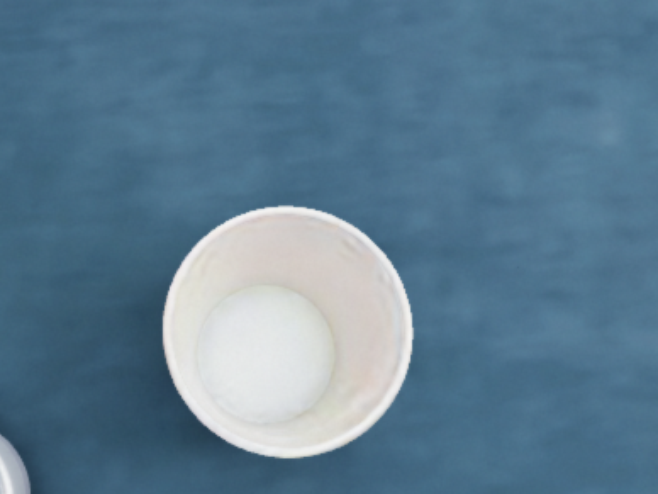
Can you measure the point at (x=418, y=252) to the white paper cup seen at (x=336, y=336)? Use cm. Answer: 5.3 cm
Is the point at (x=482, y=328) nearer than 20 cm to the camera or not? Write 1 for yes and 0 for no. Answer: 0
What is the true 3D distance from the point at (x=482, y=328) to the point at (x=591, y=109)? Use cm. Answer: 11.1 cm
